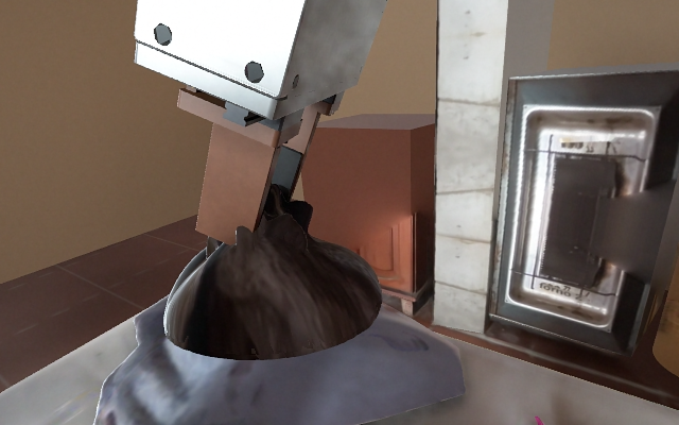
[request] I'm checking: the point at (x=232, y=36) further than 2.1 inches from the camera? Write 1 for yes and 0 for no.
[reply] 1
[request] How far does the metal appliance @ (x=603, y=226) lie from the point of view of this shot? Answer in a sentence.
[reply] The estimated depth of the metal appliance @ (x=603, y=226) from the camera is 42.2 inches.
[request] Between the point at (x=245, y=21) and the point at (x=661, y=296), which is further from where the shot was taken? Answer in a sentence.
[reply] Of the point at (x=661, y=296) and the point at (x=245, y=21), the more distant from the viewpoint is the point at (x=661, y=296).
